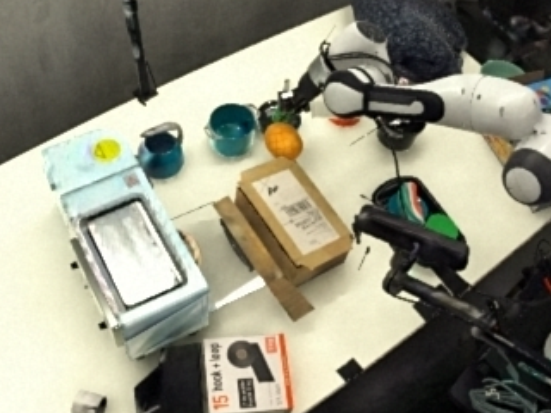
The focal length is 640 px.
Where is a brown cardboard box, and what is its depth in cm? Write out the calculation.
Location: (281, 200)
Opposite edges: (243, 170), (320, 275)
Size in the image = √((320 - 243)² + (275 - 170)²) = 130 px
Real size ≈ 28.5 cm
Depth = focal length × real size / size in the image = 640 × 28.5 / 130 = 140.3 cm
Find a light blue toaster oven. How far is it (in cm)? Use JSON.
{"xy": [135, 277], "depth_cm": 117.3}
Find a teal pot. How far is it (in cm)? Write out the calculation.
Location: (236, 133)
Opposite edges: (223, 156), (236, 103)
Size in the image = √((236 - 223)² + (156 - 103)²) = 55 px
Real size ≈ 13.9 cm
Depth = focal length × real size / size in the image = 640 × 13.9 / 55 = 161.7 cm
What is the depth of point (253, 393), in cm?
121.5
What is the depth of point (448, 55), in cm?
162.9
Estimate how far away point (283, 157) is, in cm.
144.1
